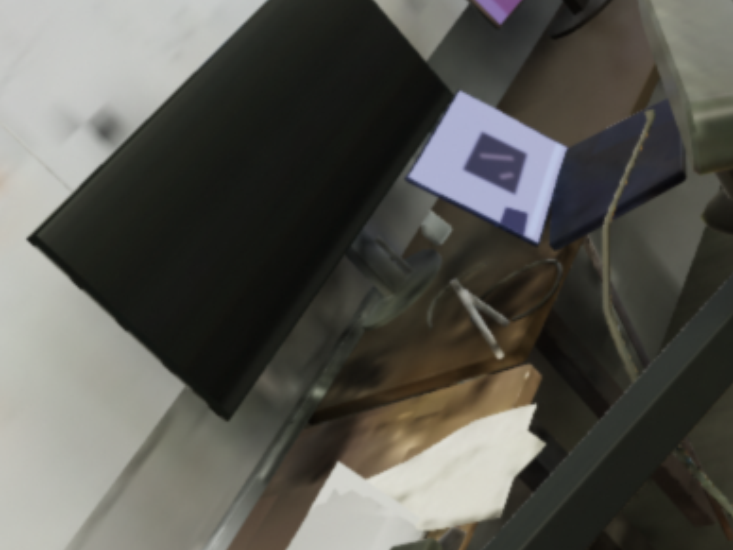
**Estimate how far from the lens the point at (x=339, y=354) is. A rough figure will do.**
about 6 feet

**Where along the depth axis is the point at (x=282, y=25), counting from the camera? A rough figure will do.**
about 6 feet

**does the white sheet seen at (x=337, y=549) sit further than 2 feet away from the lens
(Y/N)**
Y

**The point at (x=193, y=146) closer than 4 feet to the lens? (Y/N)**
N

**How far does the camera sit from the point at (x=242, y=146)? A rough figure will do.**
about 6 feet

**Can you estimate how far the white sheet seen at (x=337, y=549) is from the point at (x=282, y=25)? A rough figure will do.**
about 3 feet

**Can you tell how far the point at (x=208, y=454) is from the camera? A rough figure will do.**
about 6 feet

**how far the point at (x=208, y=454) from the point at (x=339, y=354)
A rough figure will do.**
about 1 foot

